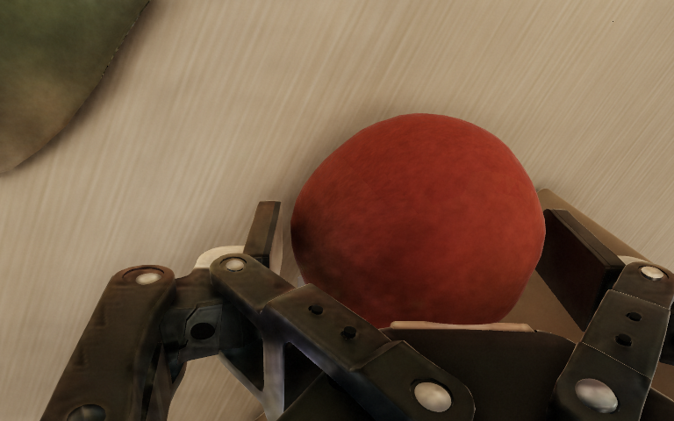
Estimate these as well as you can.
As the gripper's camera sees it, which way, up or down, to aim at the point at 555,143?
Answer: up
How far does the hand need to go straight ahead to be even with the point at 555,143? (in millimetres)
Answer: about 41 millimeters
What is the projected distance from the fingertips to the point at 664,48 along the approach direction? (in millimetres)
Answer: about 49 millimeters
How far am I from the point at 575,149, measured at the fingertips? (in millimetres)
Answer: about 94 millimeters
How far across, left or right, is the point at 664,48 from the jaws? (in millimetres)
Answer: 112 millimeters right
